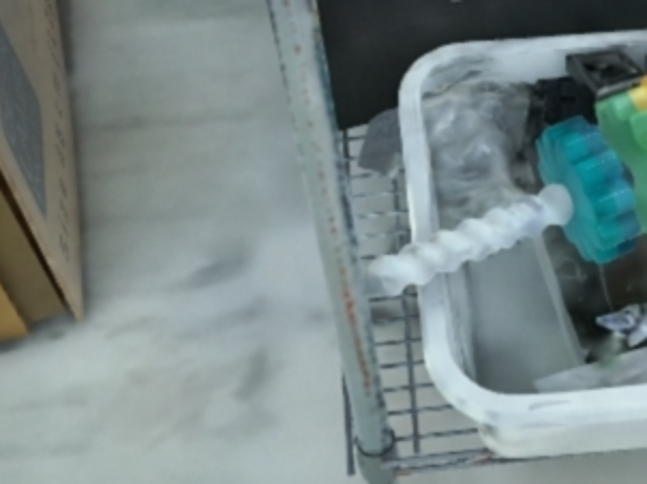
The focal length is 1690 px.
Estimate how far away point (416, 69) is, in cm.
130.9
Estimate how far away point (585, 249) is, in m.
1.175
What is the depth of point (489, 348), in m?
1.304
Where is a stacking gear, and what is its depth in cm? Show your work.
Position in the image: (590, 178)
Edges: (561, 122), (617, 257)
Span in the image = √((617 − 561)² + (257 − 122)²) = 146 px
Physical span ≈ 10.0 cm
Depth = focal length × physical span ÷ span in the image = 1690 × 10.0 ÷ 146 = 115.8 cm
